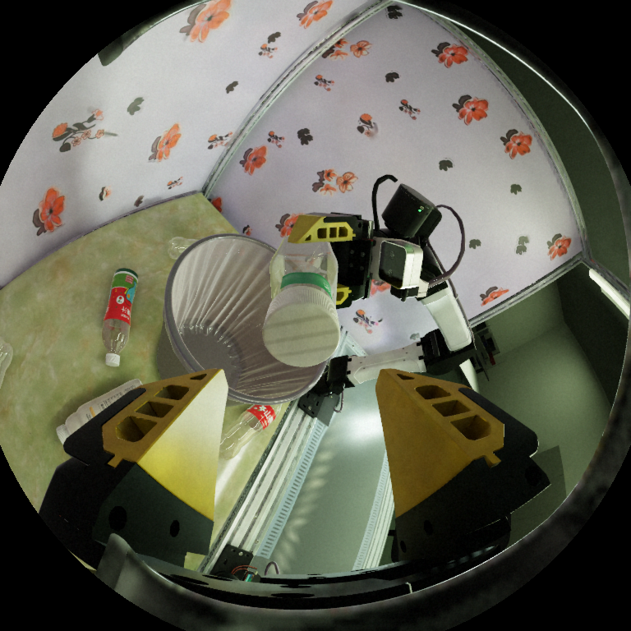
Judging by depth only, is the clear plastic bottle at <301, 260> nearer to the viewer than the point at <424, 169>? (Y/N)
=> Y.
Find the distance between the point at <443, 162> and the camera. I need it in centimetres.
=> 49.8 centimeters.
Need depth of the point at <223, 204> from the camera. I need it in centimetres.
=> 79.3 centimeters.
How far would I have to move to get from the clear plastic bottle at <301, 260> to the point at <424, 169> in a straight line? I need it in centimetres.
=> 61.9 centimeters.
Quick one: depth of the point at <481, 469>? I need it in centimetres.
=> 3.4 centimeters.
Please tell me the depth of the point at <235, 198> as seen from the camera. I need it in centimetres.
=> 76.6 centimeters.
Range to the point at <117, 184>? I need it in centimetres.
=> 36.8 centimeters.
